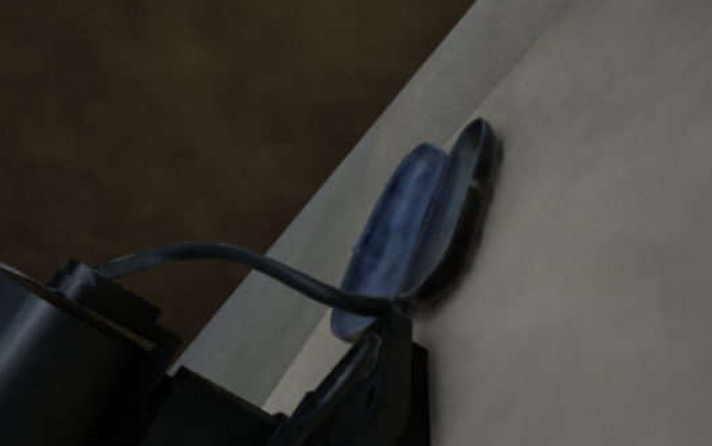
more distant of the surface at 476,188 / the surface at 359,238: The surface at 359,238
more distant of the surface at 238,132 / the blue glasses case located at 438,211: The surface at 238,132
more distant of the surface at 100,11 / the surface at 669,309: The surface at 100,11
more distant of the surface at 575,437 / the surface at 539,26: The surface at 539,26
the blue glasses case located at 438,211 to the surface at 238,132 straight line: 684 mm
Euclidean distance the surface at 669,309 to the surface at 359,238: 256 mm
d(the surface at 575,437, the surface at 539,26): 319 mm
